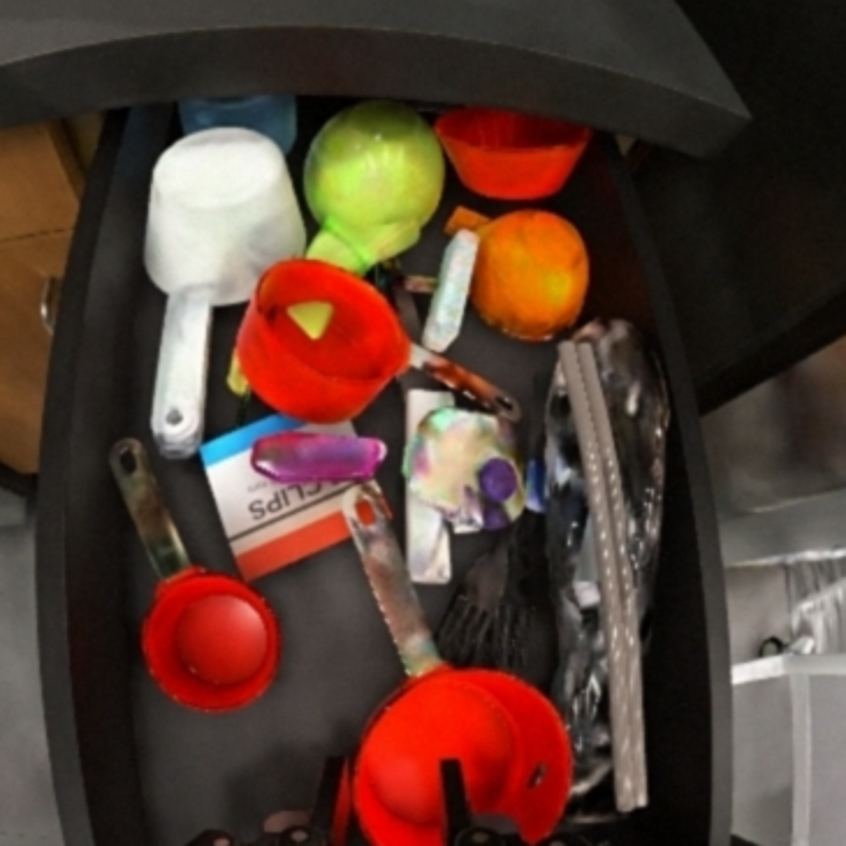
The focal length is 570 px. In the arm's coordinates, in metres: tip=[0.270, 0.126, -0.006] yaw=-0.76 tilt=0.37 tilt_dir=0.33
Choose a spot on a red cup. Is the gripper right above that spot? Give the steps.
Red cup: pixel (478, 703)
Spot straight below the gripper: (368, 736)
Error right in the image: about 0.055 m
Error up in the image: about 0.011 m
Image right, in the arm's axes = (cos(yaw), sin(yaw)) = (cos(-0.76), sin(-0.76)) = (0.725, -0.689)
Image up, in the arm's axes = (-sin(yaw), cos(yaw)) = (0.689, 0.725)
Move = error right * image right + error up * image up = 0.055 * (0.725, -0.689) + 0.011 * (0.689, 0.725) = (0.047, -0.030) m
Target = tip + move = (0.270, 0.126) + (0.047, -0.030) = (0.317, 0.096) m
Length of the move = sqrt(0.047^2 + (-0.030)^2) = 0.056 m
Lined up (within 0.02 m)? 0.056 >= 0.02, so no
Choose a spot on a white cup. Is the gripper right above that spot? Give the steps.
White cup: pixel (242, 225)
Spot straight below the gripper: (368, 736)
Error right in the image: about -0.064 m
Error up in the image: about 0.222 m
Image right, in the arm's axes = (cos(yaw), sin(yaw)) = (cos(-0.76), sin(-0.76)) = (0.725, -0.689)
Image up, in the arm's axes = (-sin(yaw), cos(yaw)) = (0.689, 0.725)
Move = error right * image right + error up * image up = -0.064 * (0.725, -0.689) + 0.222 * (0.689, 0.725) = (0.107, 0.205) m
Target = tip + move = (0.270, 0.126) + (0.107, 0.205) = (0.377, 0.331) m
Length of the move = sqrt(0.107^2 + 0.205^2) = 0.231 m
Lined up (within 0.02 m)? 0.231 >= 0.02, so no
